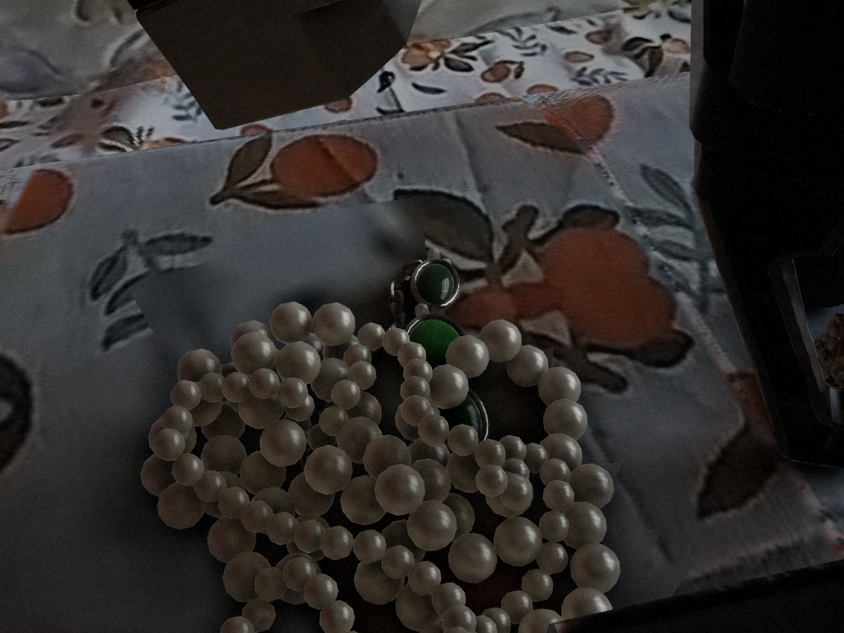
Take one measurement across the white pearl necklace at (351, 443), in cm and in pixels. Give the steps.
Physical size ≈ 6.0 cm
Edge pixels: (217, 373), (567, 556)
Size in pixels = √((567 − 217)² + (556 − 373)²) = 395 px
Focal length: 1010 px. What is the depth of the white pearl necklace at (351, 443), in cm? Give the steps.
Distance from the camera = focal length × physical size / size in pixels = 1010 × 6.0 / 395 = 15.3 cm
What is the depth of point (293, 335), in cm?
17.0
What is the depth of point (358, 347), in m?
0.17
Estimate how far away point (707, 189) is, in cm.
10.8
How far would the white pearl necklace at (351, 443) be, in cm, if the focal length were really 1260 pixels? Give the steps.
Distance from the camera = focal length × physical size / size in pixels = 1260 × 6.0 / 395 = 19.1 cm
